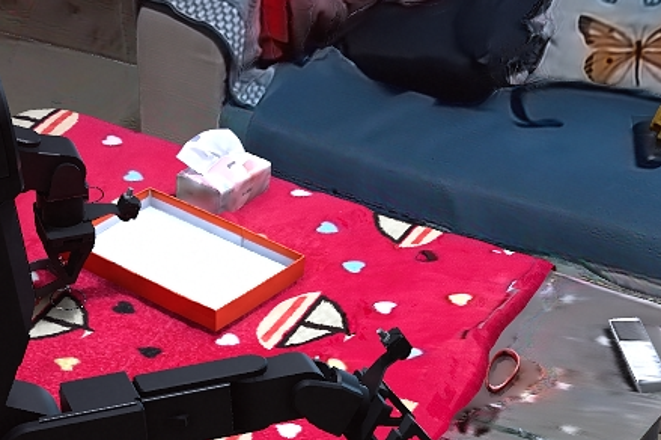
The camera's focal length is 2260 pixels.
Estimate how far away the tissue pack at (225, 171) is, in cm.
342.7
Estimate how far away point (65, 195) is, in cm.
298.5
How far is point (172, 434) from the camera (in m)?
2.502
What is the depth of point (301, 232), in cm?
327.3
